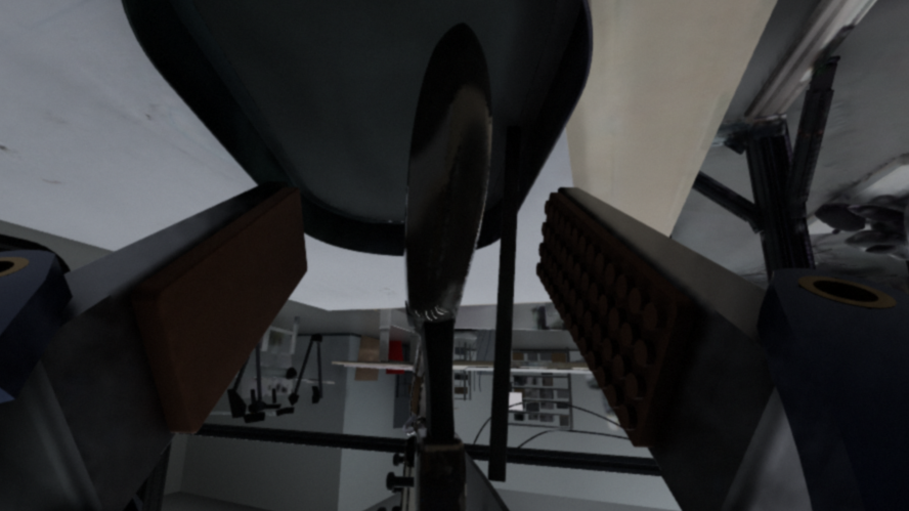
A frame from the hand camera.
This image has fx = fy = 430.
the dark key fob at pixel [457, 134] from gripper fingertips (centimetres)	2.3
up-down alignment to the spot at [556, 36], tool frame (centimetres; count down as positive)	-4.8
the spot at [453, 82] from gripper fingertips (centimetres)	3.7
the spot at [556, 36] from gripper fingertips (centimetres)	11.7
